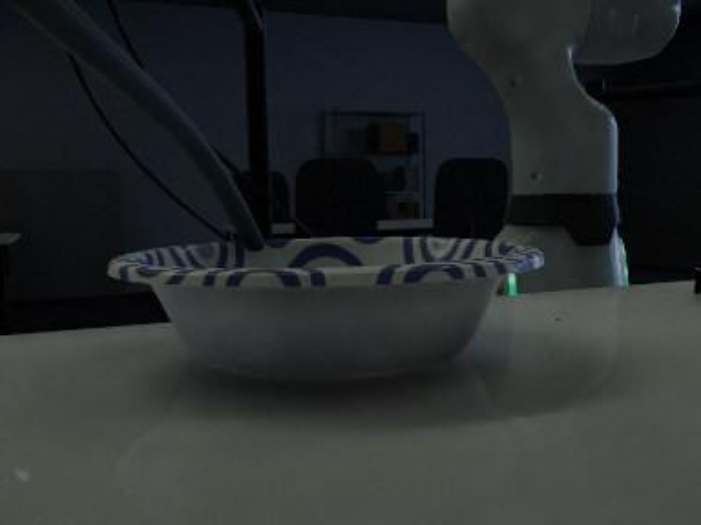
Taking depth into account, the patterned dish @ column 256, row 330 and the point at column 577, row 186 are 0.596 metres apart.
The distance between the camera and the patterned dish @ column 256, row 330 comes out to 0.217 metres.
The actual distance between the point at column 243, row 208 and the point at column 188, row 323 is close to 0.075 metres.
